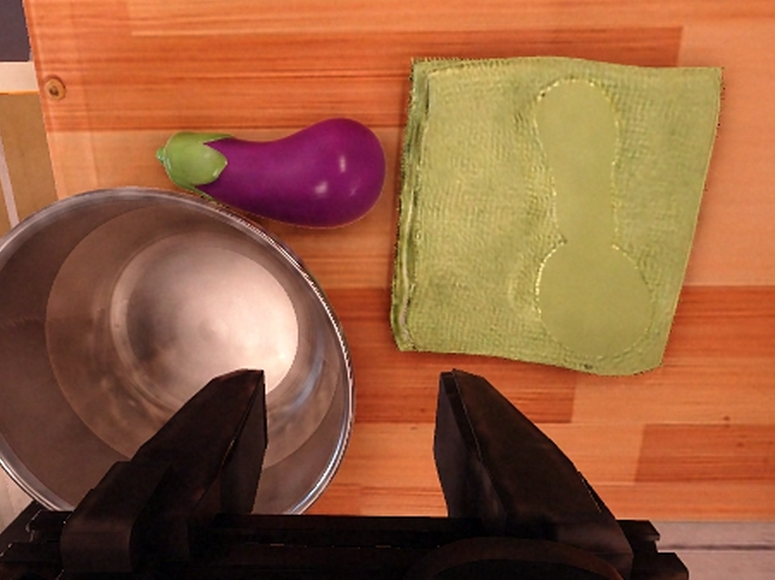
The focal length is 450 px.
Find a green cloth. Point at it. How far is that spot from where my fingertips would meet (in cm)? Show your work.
Where the fingertips would meet: at (350, 410), depth ≈ 11.0 cm
Green cloth: at (500, 181), depth ≈ 15.4 cm
Forward = object depth − fingertip depth = 15.4 − 11.0 = 4.4 cm
Right of the fingertips ≈ 5.1 cm
Down from the fingertips ≈ -6.5 cm
Total distance = √(forward² + right² + down²) = √(4.4² + 5.1² + (-6.5)²) = 9.4 cm
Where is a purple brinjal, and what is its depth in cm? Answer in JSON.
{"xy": [343, 160], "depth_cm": 14.3}
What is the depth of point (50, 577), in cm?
6.5
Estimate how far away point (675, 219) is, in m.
0.157
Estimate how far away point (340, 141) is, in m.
0.144
